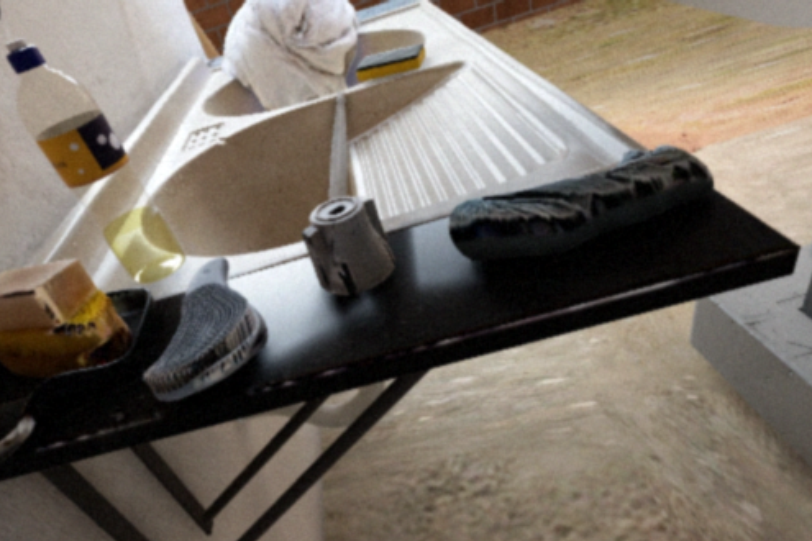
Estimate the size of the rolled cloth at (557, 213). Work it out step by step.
Real span: about 18.0 cm
Edges: (454, 245), (708, 167)
Apparent span = sqrt((708 - 454)^2 + (245 - 167)^2) = 266 px
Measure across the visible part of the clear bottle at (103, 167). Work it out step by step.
Real span: about 5.8 cm
Edges: (70, 190), (126, 153)
Apparent span = sqrt((126 - 70)^2 + (190 - 153)^2) = 67 px
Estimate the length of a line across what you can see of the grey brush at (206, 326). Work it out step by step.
Real span: about 8.3 cm
Edges: (144, 373), (244, 298)
Apparent span = sqrt((244 - 144)^2 + (373 - 298)^2) = 125 px
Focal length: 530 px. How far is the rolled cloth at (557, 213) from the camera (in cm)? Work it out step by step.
Distance = focal length * real span / apparent span = 530 * 18.0 / 266 = 35.9 cm
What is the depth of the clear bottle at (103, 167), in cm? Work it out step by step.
Distance = focal length * real span / apparent span = 530 * 5.8 / 67 = 45.9 cm
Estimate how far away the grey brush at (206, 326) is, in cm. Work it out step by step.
Distance = focal length * real span / apparent span = 530 * 8.3 / 125 = 35.2 cm
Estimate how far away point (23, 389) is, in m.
0.416
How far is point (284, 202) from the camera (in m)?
0.925
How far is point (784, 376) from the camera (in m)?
1.079
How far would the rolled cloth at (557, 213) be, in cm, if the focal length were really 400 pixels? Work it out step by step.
Distance = focal length * real span / apparent span = 400 * 18.0 / 266 = 27.1 cm
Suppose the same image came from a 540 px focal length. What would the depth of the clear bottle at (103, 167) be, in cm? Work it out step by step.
Distance = focal length * real span / apparent span = 540 * 5.8 / 67 = 46.7 cm
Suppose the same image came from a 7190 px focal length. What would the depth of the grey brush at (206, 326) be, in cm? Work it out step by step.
Distance = focal length * real span / apparent span = 7190 * 8.3 / 125 = 477.4 cm
